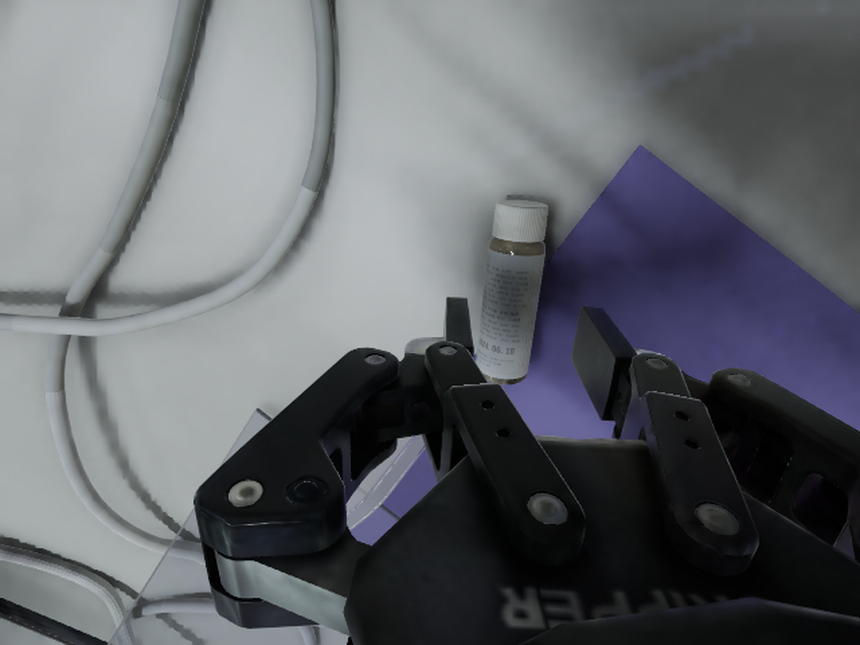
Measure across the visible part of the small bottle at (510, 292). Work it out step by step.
True span ≈ 2.3 cm
Edge pixels: (483, 288), (538, 296)
Span in the image = sqrt((538 - 483)^2 + (296 - 288)^2) = 56 px
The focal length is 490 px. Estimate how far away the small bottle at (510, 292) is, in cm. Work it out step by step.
Distance = focal length * true span / span in the image = 490 * 2.3 / 56 = 20.1 cm
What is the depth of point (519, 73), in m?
0.187
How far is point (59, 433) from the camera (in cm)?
23.3
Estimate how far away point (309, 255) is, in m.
0.219
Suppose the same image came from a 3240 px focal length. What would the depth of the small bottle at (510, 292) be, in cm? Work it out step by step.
Distance = focal length * true span / span in the image = 3240 * 2.3 / 56 = 133.1 cm
